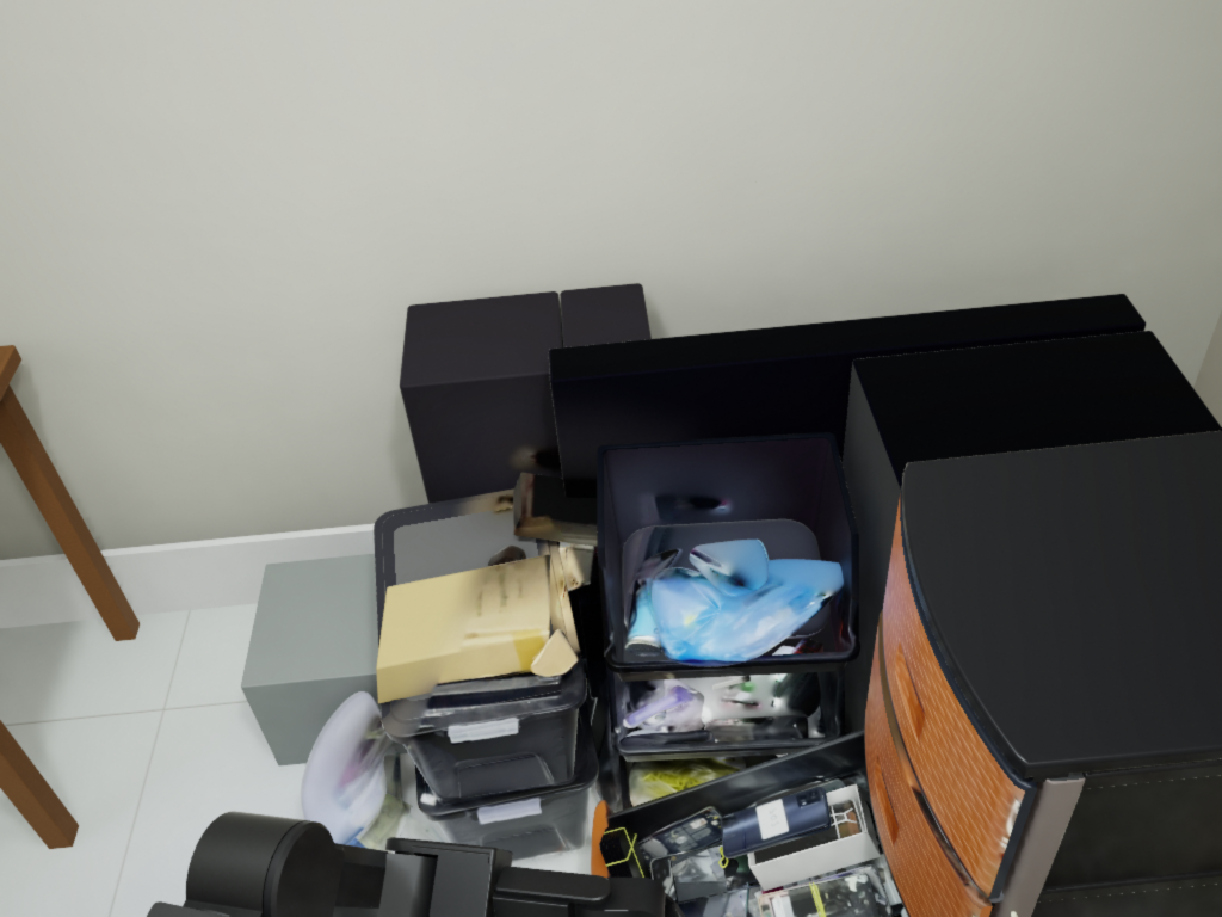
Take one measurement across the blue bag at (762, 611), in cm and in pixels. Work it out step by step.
Actual span ≈ 25.0 cm
Opposite edges: (655, 620), (824, 607)
Span in pixels = √((824 - 655)² + (620 - 607)²) = 169 px
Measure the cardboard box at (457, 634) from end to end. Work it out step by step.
Actual span ≈ 25.2 cm
Opposite edges: (378, 650), (549, 616)
Span in pixels = √((549 - 378)² + (650 - 616)²) = 174 px
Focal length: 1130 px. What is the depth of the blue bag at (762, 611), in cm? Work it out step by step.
Depth = focal length × actual span / span in pixels = 1130 × 25.0 / 169 = 167.2 cm
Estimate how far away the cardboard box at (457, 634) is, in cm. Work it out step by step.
Depth = focal length × actual span / span in pixels = 1130 × 25.2 / 174 = 163.7 cm
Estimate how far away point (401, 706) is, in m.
1.640
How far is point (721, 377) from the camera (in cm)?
173.8
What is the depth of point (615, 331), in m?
1.903
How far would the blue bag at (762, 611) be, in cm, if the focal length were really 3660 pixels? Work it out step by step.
Depth = focal length × actual span / span in pixels = 3660 × 25.0 / 169 = 541.4 cm
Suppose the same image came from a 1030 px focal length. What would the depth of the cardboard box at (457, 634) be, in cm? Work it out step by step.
Depth = focal length × actual span / span in pixels = 1030 × 25.2 / 174 = 149.2 cm
